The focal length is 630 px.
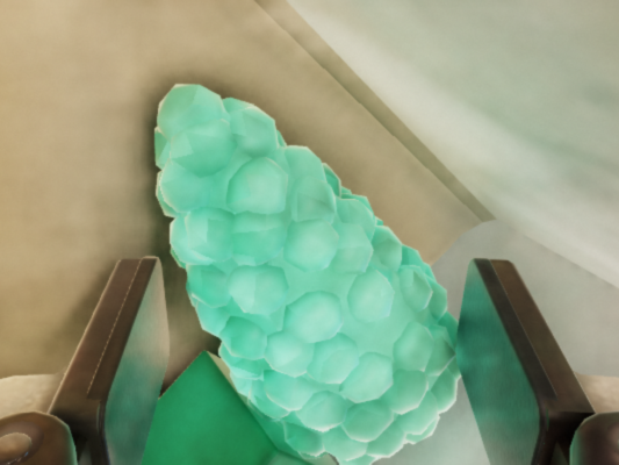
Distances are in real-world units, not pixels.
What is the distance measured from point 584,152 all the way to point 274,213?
0.043 meters

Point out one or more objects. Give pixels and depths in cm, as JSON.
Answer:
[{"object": "green toy grapes", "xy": [365, 319], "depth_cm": 10.0}]

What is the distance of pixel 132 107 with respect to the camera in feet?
0.316

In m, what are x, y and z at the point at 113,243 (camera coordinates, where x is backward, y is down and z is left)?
(-0.108, 0.002, 0.034)

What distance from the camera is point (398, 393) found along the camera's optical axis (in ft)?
0.343

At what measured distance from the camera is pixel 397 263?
0.349 feet

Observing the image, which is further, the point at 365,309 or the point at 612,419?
the point at 365,309

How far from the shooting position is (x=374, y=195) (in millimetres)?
134

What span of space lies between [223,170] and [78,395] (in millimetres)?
36

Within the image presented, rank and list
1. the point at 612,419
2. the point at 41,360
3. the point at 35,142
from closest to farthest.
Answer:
the point at 612,419 < the point at 35,142 < the point at 41,360

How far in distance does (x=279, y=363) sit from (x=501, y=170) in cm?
4.6

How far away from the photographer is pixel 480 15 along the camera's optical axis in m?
0.052

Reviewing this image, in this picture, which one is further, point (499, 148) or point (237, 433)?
point (237, 433)

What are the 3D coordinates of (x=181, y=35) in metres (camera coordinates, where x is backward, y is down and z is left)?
(-0.094, -0.029, 0.019)

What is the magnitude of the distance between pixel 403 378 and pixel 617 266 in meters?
0.039

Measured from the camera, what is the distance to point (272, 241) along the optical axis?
0.092m

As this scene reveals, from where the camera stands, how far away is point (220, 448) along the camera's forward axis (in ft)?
0.381

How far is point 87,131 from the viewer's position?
0.095m
